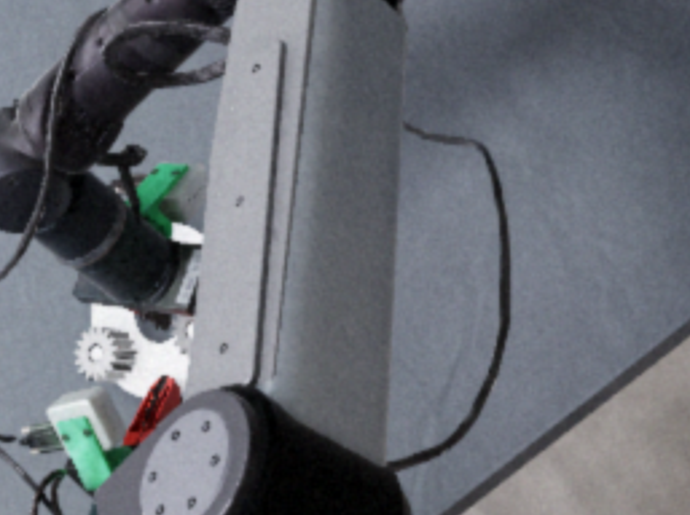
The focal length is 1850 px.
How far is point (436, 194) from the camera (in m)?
1.32
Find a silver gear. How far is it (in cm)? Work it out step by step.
Pixel: (111, 350)
Edge pixels: (78, 355), (131, 355)
Apparent size = 131 - 78 = 53 px
Actual size ≈ 4.1 cm
Depth = focal length · actual size / apparent size = 1850 · 4.1 / 53 = 143.1 cm
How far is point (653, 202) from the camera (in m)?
1.23
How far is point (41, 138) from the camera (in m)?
1.16
